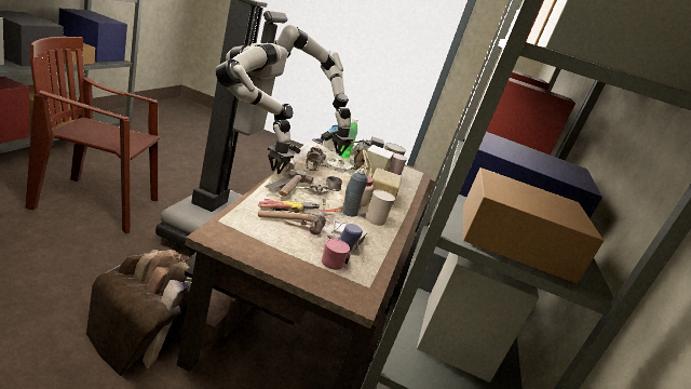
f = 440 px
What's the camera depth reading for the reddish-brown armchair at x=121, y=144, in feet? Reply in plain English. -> I'd estimate 6.7ft.
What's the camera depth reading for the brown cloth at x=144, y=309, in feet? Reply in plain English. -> I'd estimate 4.9ft.
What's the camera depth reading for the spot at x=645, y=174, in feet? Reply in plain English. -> I'd estimate 3.5ft.
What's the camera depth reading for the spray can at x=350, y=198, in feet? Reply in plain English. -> I'd estimate 5.9ft.
